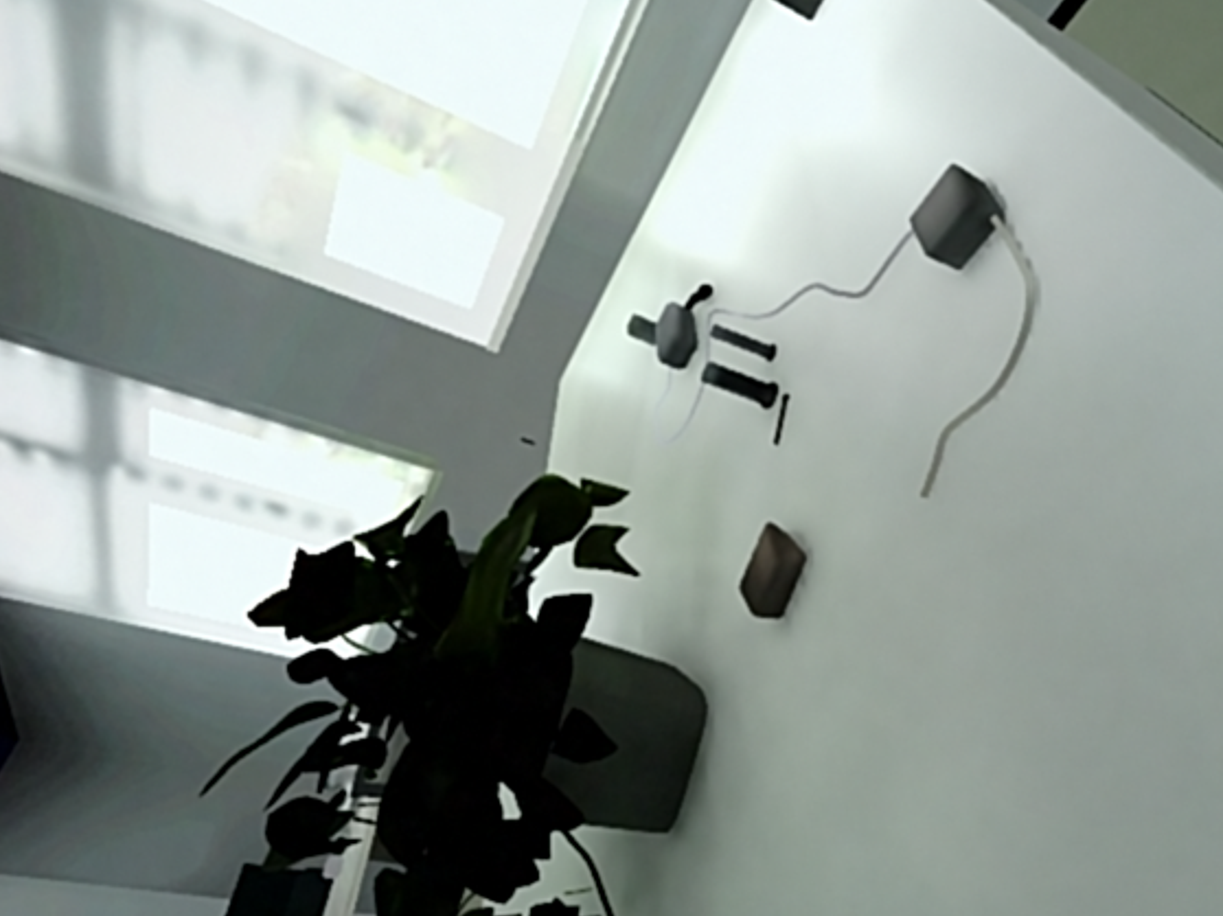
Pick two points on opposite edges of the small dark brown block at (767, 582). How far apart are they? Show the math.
True size ≈ 6.5 cm
Edge pixels: (754, 615), (788, 535)
Size in the image = sqrt((788 - 754)^2 + (615 - 535)^2) = 87 px
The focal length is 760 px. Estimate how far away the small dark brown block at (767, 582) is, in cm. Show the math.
Distance from the camera = focal length * true size / size in the image = 760 * 6.5 / 87 = 56.8 cm
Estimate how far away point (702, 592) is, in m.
0.73
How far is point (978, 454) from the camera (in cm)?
44.6
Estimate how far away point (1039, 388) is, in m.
0.42
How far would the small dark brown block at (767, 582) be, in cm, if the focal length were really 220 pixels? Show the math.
Distance from the camera = focal length * true size / size in the image = 220 * 6.5 / 87 = 16.4 cm
